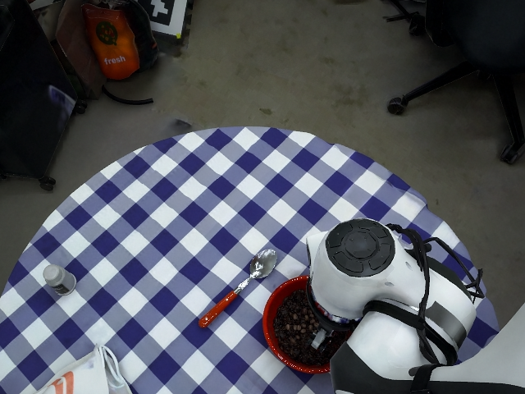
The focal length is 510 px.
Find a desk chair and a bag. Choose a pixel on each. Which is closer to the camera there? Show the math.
Desk chair: at (471, 28), depth ≈ 158.0 cm
Bag: at (132, 52), depth ≈ 201.9 cm
Depths: 158.0 < 201.9
Closer: desk chair
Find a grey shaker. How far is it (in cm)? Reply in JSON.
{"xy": [64, 286], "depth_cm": 95.3}
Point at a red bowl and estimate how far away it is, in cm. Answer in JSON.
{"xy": [273, 300], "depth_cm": 87.5}
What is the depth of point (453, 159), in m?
1.84
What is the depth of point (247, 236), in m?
0.99
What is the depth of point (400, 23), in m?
2.16
